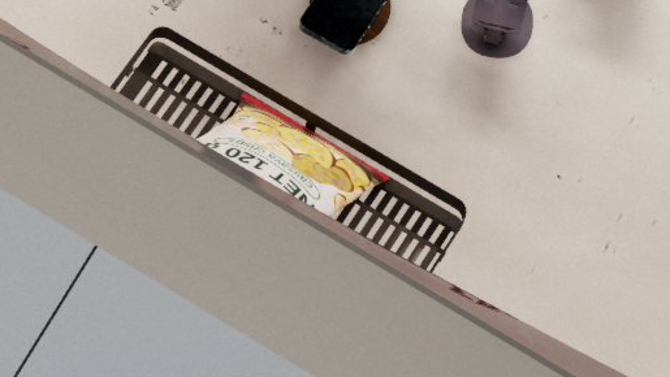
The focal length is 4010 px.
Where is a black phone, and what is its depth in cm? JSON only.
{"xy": [344, 3], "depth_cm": 462.3}
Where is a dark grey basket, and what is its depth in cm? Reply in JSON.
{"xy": [402, 193], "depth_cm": 434.7}
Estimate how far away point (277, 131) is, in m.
4.294
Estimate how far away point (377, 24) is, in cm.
471.1
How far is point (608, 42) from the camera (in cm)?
470.4
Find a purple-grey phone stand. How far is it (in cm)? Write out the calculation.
Pixel: (506, 13)
Opposite edges: (462, 12), (531, 29)
Size in pixels = sqrt((531 - 462)^2 + (29 - 12)^2) = 71 px
Actual size ≈ 8.4 cm
Depth = focal length * actual size / size in pixels = 4010 * 8.4 / 71 = 474.4 cm
